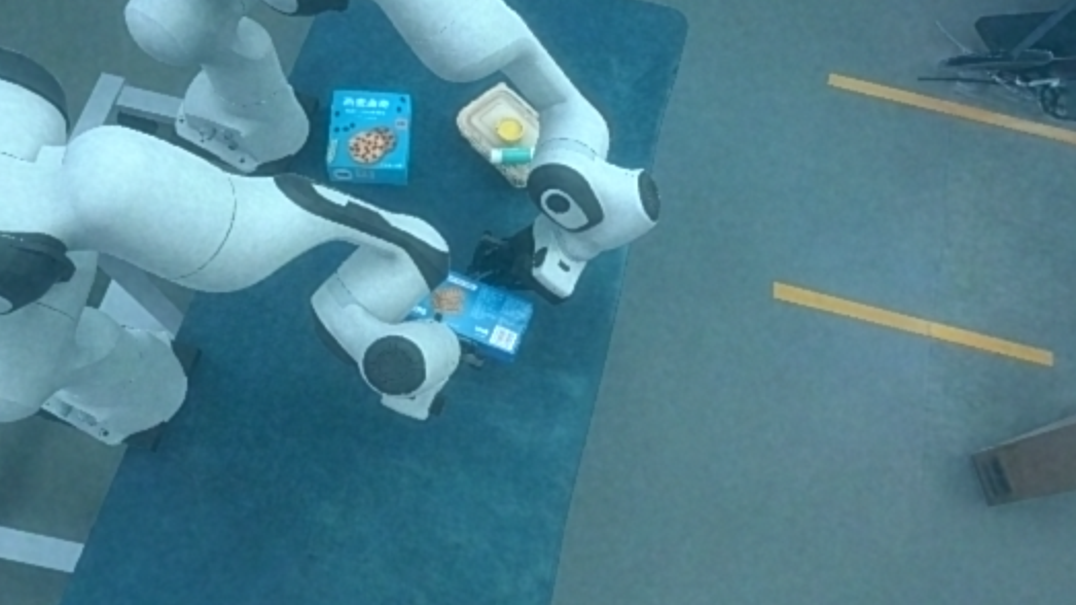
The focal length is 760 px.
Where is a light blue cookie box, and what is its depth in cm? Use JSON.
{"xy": [361, 145], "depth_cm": 132.7}
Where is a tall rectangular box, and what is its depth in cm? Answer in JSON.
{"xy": [1025, 459], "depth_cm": 189.5}
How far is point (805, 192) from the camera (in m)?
2.313
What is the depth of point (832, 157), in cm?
236.6
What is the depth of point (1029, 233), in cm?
235.4
